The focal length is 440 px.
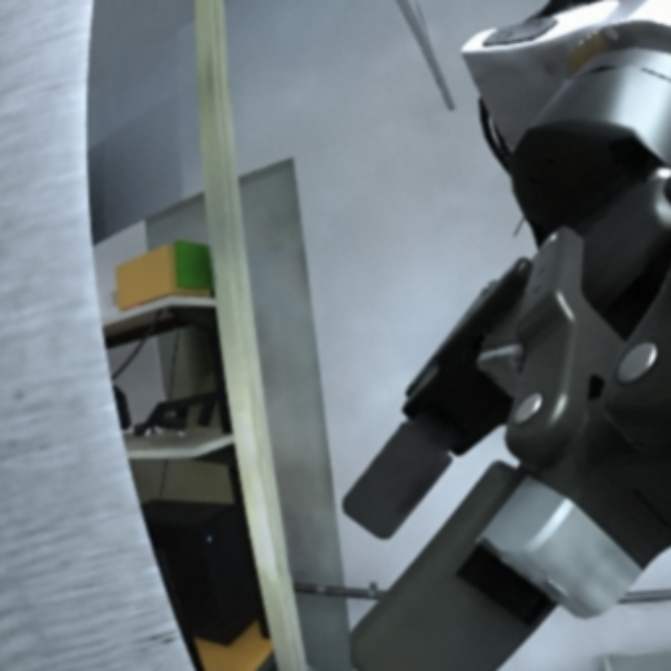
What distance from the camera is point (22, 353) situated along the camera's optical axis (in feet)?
0.266

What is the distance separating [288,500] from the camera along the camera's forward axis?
1584 mm

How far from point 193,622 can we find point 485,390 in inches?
60.44

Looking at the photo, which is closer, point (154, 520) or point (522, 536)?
point (522, 536)

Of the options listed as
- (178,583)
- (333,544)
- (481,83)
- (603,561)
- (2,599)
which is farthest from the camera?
(333,544)

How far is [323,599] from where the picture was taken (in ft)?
5.005

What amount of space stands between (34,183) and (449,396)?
131 millimetres

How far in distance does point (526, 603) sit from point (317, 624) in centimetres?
187.6

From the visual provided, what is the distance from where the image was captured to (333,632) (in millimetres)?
1508

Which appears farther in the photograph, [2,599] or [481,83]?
[481,83]

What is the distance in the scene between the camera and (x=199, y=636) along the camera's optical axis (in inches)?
47.50

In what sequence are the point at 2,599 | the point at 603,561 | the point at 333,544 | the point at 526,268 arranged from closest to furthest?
the point at 603,561, the point at 2,599, the point at 526,268, the point at 333,544

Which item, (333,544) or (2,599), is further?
(333,544)

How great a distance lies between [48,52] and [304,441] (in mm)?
1544

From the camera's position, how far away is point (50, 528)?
7.9 centimetres

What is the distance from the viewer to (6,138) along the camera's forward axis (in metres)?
0.082

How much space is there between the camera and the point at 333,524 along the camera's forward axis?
59.46 inches

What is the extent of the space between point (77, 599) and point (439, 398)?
0.396 feet

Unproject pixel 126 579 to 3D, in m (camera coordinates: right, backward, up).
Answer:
(-0.051, -0.085, -0.056)

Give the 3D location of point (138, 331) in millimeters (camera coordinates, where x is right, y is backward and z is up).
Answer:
(-643, -1360, 37)

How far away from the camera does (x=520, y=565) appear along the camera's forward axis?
1.62 inches

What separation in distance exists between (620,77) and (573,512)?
0.109 meters

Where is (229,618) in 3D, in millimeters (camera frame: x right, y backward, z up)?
(-355, -1198, -917)
